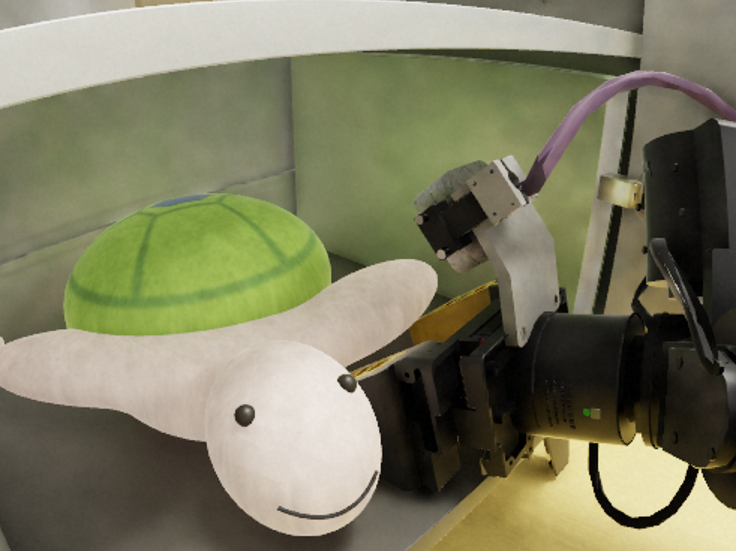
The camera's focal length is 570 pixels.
Give me the range from the camera to the plush turtle toy at (x=276, y=402).
Answer:
The camera is separated from the plush turtle toy at (x=276, y=402) by 18.4 cm.
How far apart, point to point, are the plush turtle toy at (x=276, y=402) and the spot at pixel (x=87, y=411)?
Answer:
The vector from the plush turtle toy at (x=276, y=402) to the spot at pixel (x=87, y=411) has a length of 17.6 cm.
I need to know: is the spot at pixel (x=457, y=367) nearer the camera than the spot at pixel (x=598, y=514) is?
Answer:
Yes
I'd like the distance from the camera to the spot at pixel (x=610, y=172).
Answer:
The spot at pixel (x=610, y=172) sits 31.5 cm from the camera.
The spot at pixel (x=87, y=411) or the spot at pixel (x=697, y=24): which one is farther away from the camera?
Answer:
Seen from the camera, of the spot at pixel (x=87, y=411) and the spot at pixel (x=697, y=24) the further one is the spot at pixel (x=87, y=411).
Give me the range from the camera to the spot at pixel (x=192, y=322).
Answer:
The spot at pixel (x=192, y=322) is at a depth of 25.9 cm.
The spot at pixel (x=697, y=24) and the spot at pixel (x=192, y=322): distance?
Answer:
Measured point to point, the spot at pixel (x=697, y=24) and the spot at pixel (x=192, y=322) are 30.2 cm apart.
